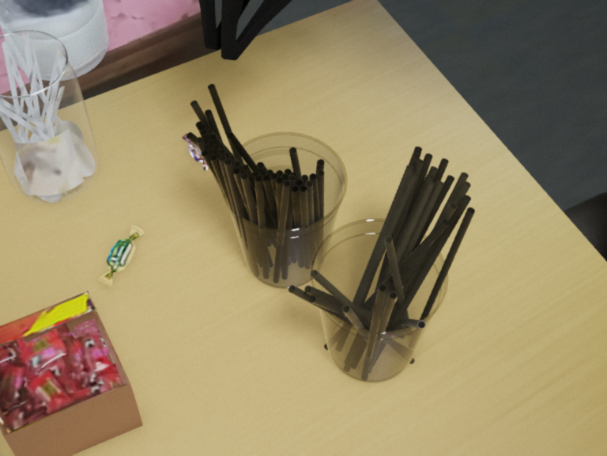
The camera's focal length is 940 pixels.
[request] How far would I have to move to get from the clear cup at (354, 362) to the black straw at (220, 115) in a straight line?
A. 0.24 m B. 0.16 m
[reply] A. 0.24 m
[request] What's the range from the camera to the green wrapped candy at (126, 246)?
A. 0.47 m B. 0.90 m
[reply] B. 0.90 m
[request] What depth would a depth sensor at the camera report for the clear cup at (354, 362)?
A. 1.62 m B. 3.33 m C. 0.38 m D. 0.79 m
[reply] D. 0.79 m
